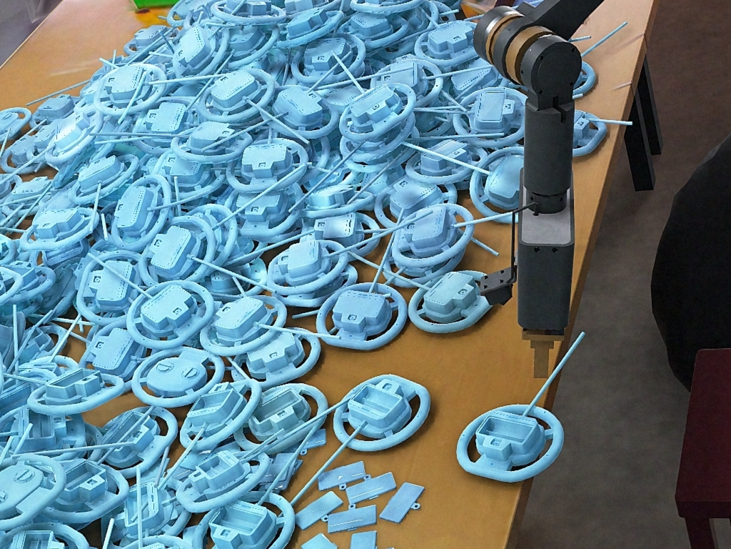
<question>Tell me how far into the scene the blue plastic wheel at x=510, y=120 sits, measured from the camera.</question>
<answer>roughly 1.77 m</answer>
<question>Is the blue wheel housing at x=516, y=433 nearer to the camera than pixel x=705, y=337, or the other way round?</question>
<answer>the blue wheel housing at x=516, y=433</answer>
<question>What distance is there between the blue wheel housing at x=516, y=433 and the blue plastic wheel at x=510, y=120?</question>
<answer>roughly 0.55 m</answer>
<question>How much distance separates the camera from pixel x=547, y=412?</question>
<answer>roughly 1.36 m</answer>
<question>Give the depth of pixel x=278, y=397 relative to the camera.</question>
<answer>roughly 1.48 m</answer>
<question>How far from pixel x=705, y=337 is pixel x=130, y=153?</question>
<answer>roughly 1.00 m</answer>
